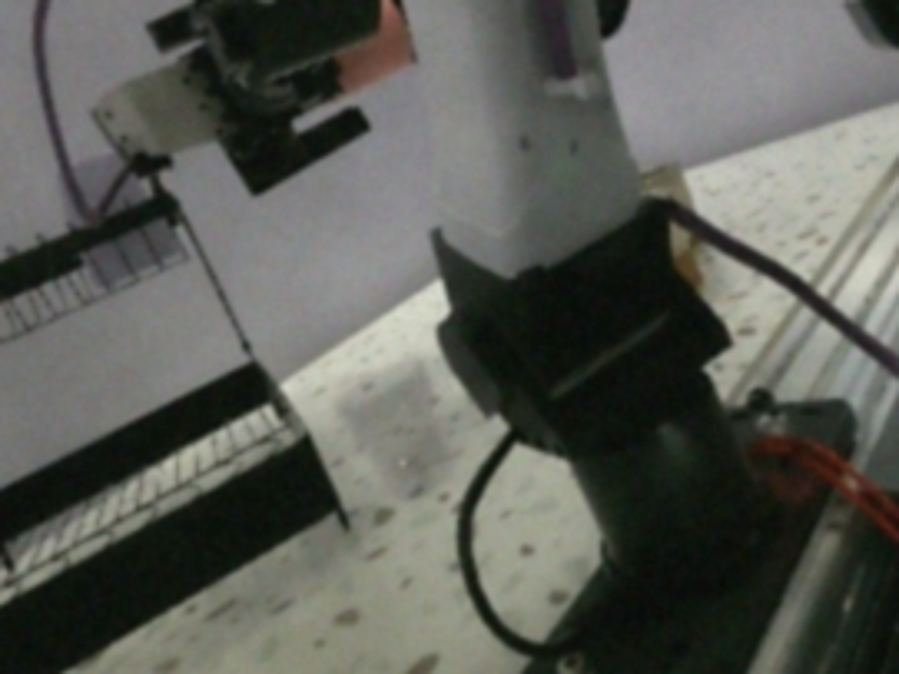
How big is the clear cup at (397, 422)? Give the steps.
Actual span ≈ 8.8 cm
Opposite edges: (374, 375), (432, 491)
Span in pixels = √((432 − 374)² + (491 − 375)²) = 130 px
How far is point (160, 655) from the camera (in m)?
0.461
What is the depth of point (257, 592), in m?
0.484
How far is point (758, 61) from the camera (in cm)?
115.2
